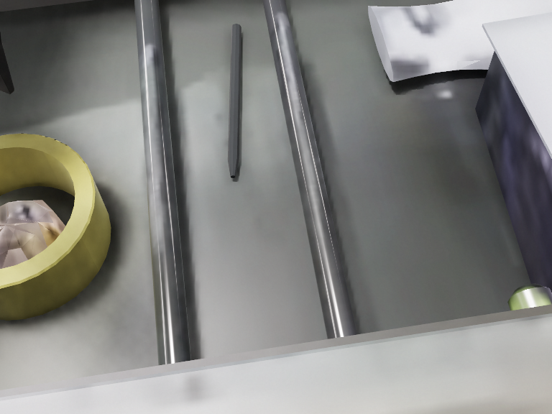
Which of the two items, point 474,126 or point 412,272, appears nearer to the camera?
point 412,272

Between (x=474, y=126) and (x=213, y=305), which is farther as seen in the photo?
(x=474, y=126)

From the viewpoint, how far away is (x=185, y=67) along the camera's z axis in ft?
1.604

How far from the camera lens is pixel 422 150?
17.59 inches

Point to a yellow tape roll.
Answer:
(61,283)

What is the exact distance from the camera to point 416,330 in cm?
27.4

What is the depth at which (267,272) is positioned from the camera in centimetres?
40.5

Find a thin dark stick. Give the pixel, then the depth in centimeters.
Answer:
(234,111), 45.7 centimeters

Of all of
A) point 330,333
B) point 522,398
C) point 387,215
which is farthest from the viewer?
point 387,215

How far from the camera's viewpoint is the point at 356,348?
262 millimetres

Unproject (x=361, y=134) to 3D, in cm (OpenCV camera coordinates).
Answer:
(5.5, -4.6, 45.5)

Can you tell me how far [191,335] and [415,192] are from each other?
0.519 feet

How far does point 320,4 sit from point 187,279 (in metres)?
0.234

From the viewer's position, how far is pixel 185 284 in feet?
1.319

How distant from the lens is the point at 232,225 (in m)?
0.422

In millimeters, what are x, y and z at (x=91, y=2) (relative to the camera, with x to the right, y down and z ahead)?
(-135, -150, 525)

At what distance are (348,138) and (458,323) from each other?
201 mm

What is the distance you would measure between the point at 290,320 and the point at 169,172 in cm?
10.9

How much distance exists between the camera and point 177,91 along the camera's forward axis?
477 mm
